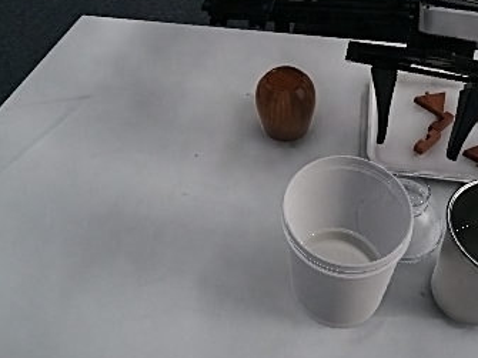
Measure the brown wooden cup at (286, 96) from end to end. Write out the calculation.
Actual size ≈ 9.6 cm
Edges: (286, 65), (286, 142)
Size in the image = 142 − 65 = 77 px
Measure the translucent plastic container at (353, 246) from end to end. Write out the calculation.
Actual size ≈ 15.7 cm
Edges: (347, 155), (347, 328)
Size in the image = 328 − 155 = 173 px
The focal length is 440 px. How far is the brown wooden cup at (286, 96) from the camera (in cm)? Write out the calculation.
Depth = focal length × actual size ÷ size in the image = 440 × 9.6 ÷ 77 = 54.9 cm
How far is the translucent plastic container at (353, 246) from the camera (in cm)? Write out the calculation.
Depth = focal length × actual size ÷ size in the image = 440 × 15.7 ÷ 173 = 39.9 cm
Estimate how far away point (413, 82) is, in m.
0.617
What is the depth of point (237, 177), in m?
0.533
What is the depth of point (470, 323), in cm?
39.5
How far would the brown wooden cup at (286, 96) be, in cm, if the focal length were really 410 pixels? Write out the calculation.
Depth = focal length × actual size ÷ size in the image = 410 × 9.6 ÷ 77 = 51.1 cm
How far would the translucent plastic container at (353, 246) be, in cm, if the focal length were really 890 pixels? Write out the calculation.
Depth = focal length × actual size ÷ size in the image = 890 × 15.7 ÷ 173 = 80.8 cm
